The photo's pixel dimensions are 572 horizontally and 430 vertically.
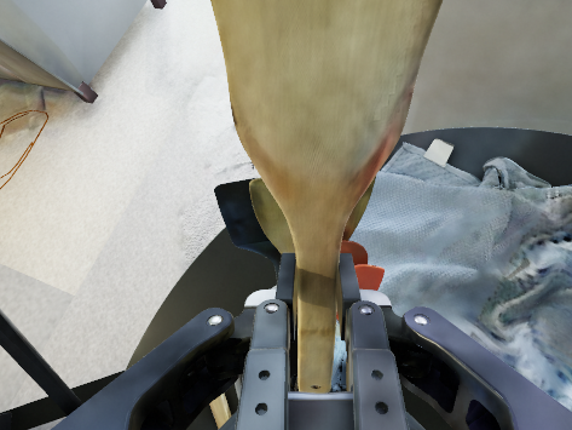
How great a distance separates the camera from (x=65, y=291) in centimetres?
138.8

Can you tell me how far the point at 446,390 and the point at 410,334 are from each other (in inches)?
0.95

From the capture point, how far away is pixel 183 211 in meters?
1.42

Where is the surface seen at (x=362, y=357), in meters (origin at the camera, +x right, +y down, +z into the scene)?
(0.021, 0.040, 0.086)

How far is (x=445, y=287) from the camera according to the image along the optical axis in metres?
0.40

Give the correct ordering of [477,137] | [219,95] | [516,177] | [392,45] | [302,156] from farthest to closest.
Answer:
[219,95] > [477,137] > [516,177] > [302,156] > [392,45]

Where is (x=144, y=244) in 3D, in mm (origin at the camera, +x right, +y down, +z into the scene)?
(-596, 122, 1397)

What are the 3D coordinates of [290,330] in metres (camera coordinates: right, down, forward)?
(0.002, 0.045, 0.126)

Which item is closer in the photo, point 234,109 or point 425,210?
point 234,109

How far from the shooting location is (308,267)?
141 millimetres

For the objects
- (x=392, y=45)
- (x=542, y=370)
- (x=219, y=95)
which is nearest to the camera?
(x=392, y=45)

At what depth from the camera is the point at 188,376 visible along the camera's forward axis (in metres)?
0.11

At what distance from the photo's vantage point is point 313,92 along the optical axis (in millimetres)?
87

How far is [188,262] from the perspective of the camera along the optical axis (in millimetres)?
1327

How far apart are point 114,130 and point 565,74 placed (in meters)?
1.82

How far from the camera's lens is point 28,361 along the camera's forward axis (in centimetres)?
7.9

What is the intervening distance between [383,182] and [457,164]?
12.5 cm

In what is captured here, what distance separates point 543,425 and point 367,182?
7.9 cm

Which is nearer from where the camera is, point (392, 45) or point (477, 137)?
point (392, 45)

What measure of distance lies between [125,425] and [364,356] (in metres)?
0.06

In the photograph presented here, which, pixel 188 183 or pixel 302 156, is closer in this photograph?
pixel 302 156

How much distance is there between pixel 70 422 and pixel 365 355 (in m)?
0.07

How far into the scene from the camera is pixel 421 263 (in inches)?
16.37
